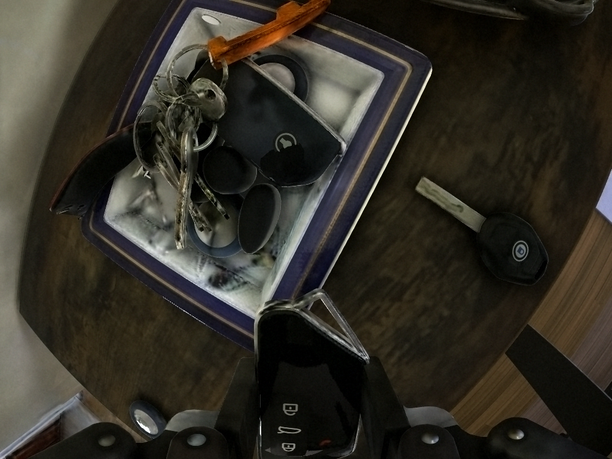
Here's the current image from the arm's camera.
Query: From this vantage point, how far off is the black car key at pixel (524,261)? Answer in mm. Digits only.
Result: 130
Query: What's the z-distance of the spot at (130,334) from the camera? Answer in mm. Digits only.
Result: 187
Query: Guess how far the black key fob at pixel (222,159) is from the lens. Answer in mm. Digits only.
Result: 125
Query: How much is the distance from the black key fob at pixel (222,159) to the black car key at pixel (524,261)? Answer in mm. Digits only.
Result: 155
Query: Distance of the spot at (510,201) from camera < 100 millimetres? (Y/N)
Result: N
